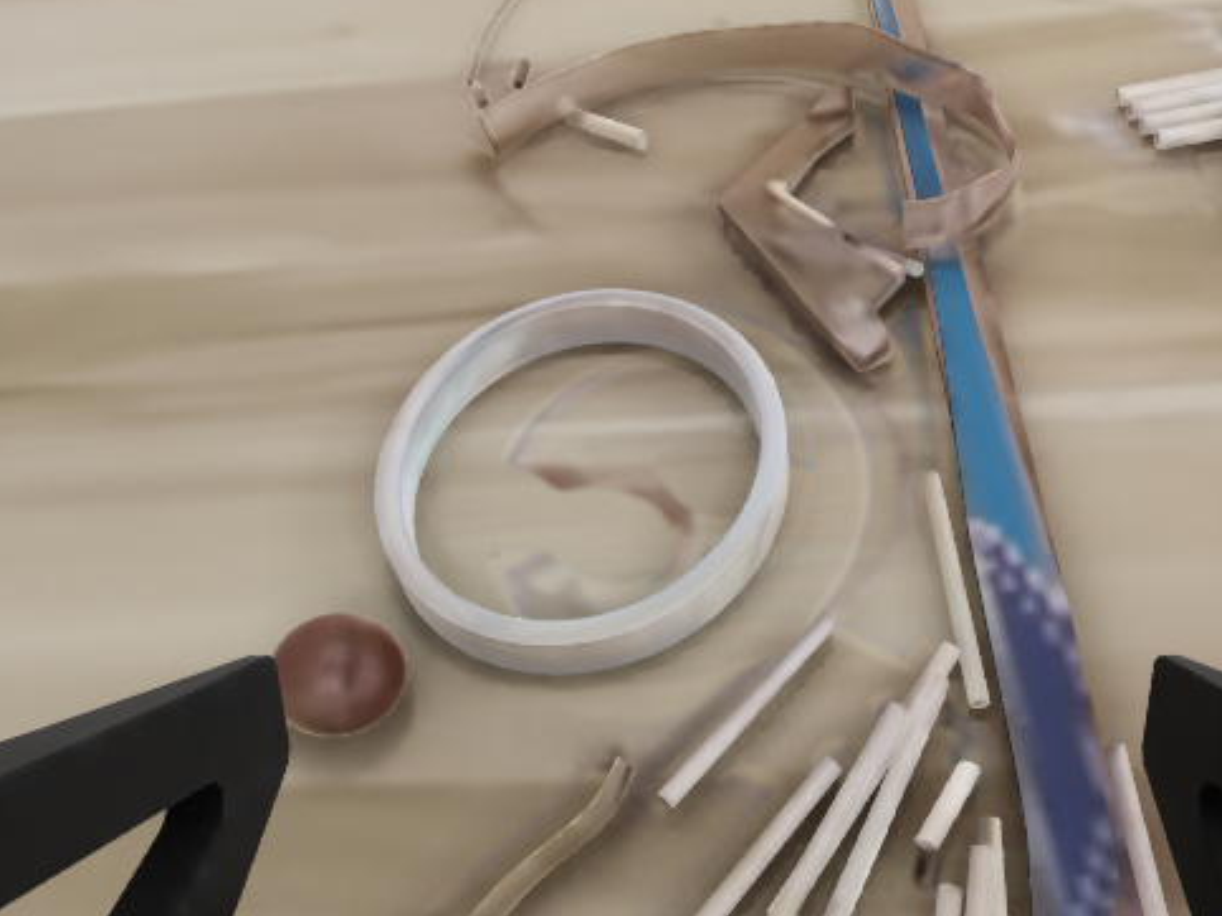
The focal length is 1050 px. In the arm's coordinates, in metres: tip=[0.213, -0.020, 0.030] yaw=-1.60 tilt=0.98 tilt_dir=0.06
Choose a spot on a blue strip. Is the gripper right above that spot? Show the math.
Blue strip: at (1073, 899)
Going straight down, the gripper lands at: (785, 868)
Gap right in the picture ~ 0.047 m
Gap up in the picture ~ -0.008 m
Picture right, in the arm's axes = (cos(yaw), sin(yaw)) = (cos(-1.60), sin(-1.60)) = (-0.029, -1.000)
Picture up, in the arm's axes = (-sin(yaw), cos(yaw)) = (1.000, -0.029)
Move = gap right * picture right + gap up * picture up = 0.047 * (-0.029, -1.000) + (-0.008) * (1.000, -0.029) = (-0.009, -0.047) m
Goal = tip + move = (0.213, -0.020) + (-0.009, -0.047) = (0.204, -0.067) m
Length of the move = sqrt((-0.009)**2 + (-0.047)**2) = 0.048 m
Lined up (within 0.02 m)? 0.048 >= 0.02, so no
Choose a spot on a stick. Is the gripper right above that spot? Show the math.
Stick: at (717, 912)
Going straight down, the gripper lands at: (785, 868)
Gap right in the picture ~ -0.011 m
Gap up in the picture ~ -0.008 m
Picture right, in the arm's axes = (cos(yaw), sin(yaw)) = (cos(-1.60), sin(-1.60)) = (-0.029, -1.000)
Picture up, in the arm's axes = (-sin(yaw), cos(yaw)) = (1.000, -0.029)
Move = gap right * picture right + gap up * picture up = -0.011 * (-0.029, -1.000) + (-0.008) * (1.000, -0.029) = (-0.008, 0.011) m
Goal = tip + move = (0.213, -0.020) + (-0.008, 0.011) = (0.205, -0.009) m
Length of the move = sqrt((-0.008)**2 + 0.011**2) = 0.014 m
Lined up (within 0.02 m)? 0.014 < 0.02, so yes
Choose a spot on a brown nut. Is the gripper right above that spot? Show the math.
Brown nut: at (330, 679)
Going straight down, the gripper lands at: (785, 868)
Gap right in the picture ~ -0.083 m
Gap up in the picture ~ 0.030 m
Picture right, in the arm's axes = (cos(yaw), sin(yaw)) = (cos(-1.60), sin(-1.60)) = (-0.029, -1.000)
Picture up, in the arm's axes = (-sin(yaw), cos(yaw)) = (1.000, -0.029)
Move = gap right * picture right + gap up * picture up = -0.083 * (-0.029, -1.000) + 0.030 * (1.000, -0.029) = (0.032, 0.082) m
Goal = tip + move = (0.213, -0.020) + (0.032, 0.082) = (0.245, 0.062) m
Length of the move = sqrt(0.032**2 + 0.082**2) = 0.088 m
Lined up (within 0.02 m)? 0.088 >= 0.02, so no
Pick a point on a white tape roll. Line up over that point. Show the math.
White tape roll: at (641, 312)
Going straight down, the gripper lands at: (785, 868)
Gap right in the picture ~ -0.032 m
Gap up in the picture ~ 0.122 m
Picture right, in the arm's axes = (cos(yaw), sin(yaw)) = (cos(-1.60), sin(-1.60)) = (-0.029, -1.000)
Picture up, in the arm's axes = (-sin(yaw), cos(yaw)) = (1.000, -0.029)
Move = gap right * picture right + gap up * picture up = -0.032 * (-0.029, -1.000) + 0.122 * (1.000, -0.029) = (0.123, 0.028) m
Goal = tip + move = (0.213, -0.020) + (0.123, 0.028) = (0.336, 0.008) m
Length of the move = sqrt(0.123**2 + 0.028**2) = 0.126 m
Lined up to begin with (within 0.02 m)? 0.126 >= 0.02, so no
